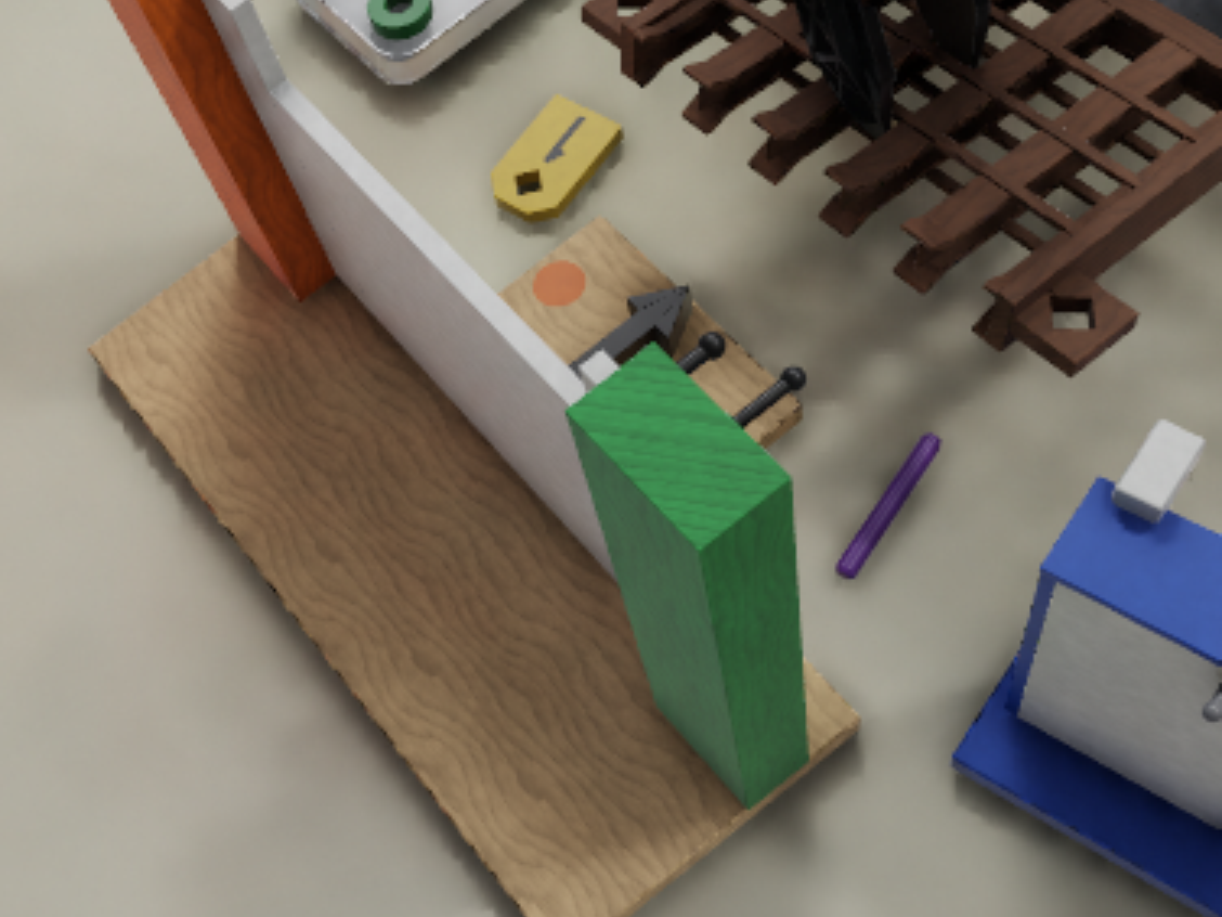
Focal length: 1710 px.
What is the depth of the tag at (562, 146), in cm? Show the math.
Actual size ≈ 6.0 cm
Edge pixels: (510, 211), (593, 110)
Size in pixels = √((593 - 510)² + (211 - 110)²) = 131 px
Depth = focal length × actual size / size in pixels = 1710 × 6.0 / 131 = 78.3 cm
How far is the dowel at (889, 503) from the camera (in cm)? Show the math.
Actual size ≈ 6.7 cm
Edge pixels: (841, 577), (935, 435)
Size in pixels = √((935 - 841)² + (577 - 435)²) = 170 px
Depth = focal length × actual size / size in pixels = 1710 × 6.7 / 170 = 67.4 cm
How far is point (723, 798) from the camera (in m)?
0.599
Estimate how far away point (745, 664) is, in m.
0.474
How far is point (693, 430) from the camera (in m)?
0.405
